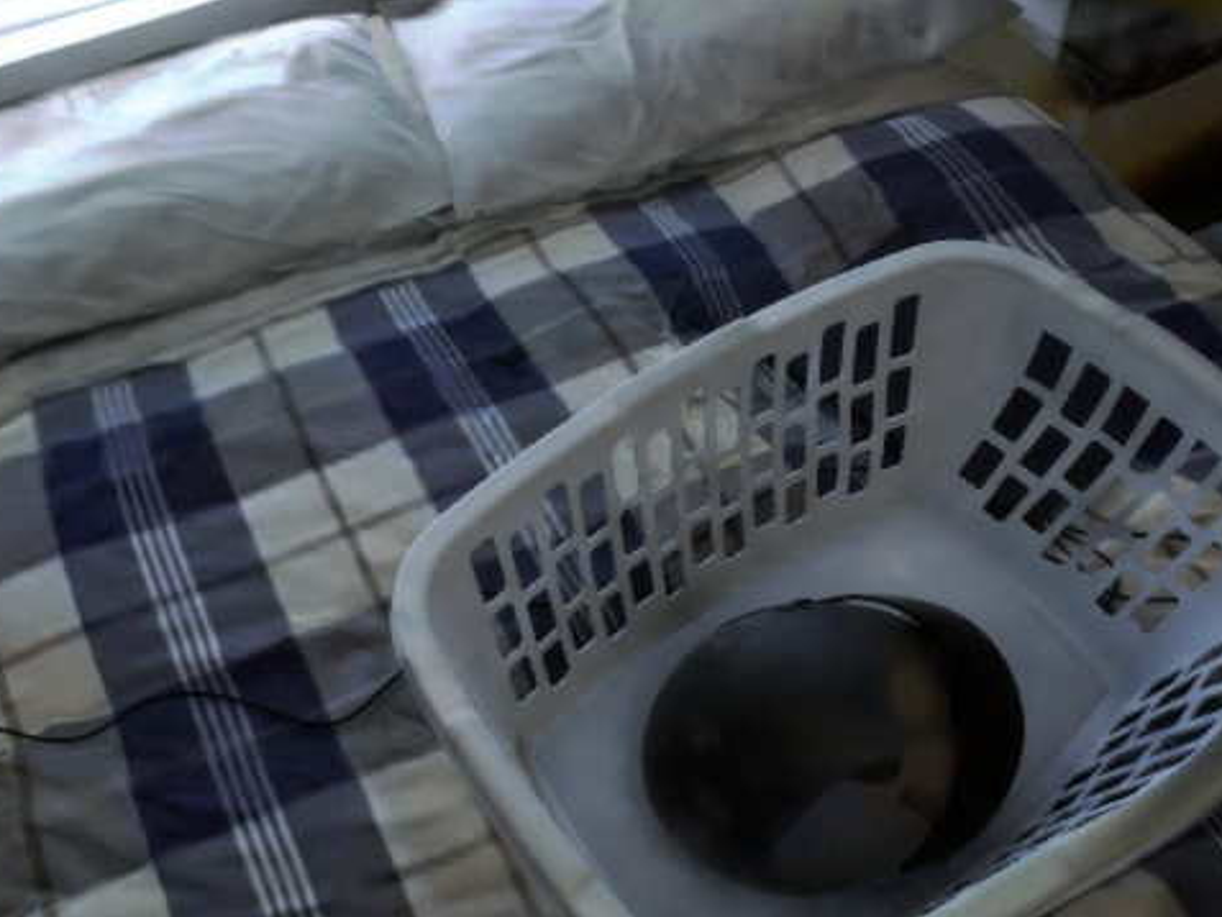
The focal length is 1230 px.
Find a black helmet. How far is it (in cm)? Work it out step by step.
Position in the image: (803, 792)
Edges: (645, 791), (1019, 697)
Size in pixels = √((1019 − 645)² + (791 − 697)²) = 386 px
Real size ≈ 27.7 cm
Depth = focal length × real size ÷ size in pixels = 1230 × 27.7 ÷ 386 = 88.3 cm
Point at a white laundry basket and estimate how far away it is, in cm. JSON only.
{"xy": [1054, 631], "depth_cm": 104.0}
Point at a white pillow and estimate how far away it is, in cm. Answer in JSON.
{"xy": [641, 80], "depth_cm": 143.1}
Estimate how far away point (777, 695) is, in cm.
85.2
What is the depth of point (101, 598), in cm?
107.7
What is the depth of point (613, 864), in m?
0.94
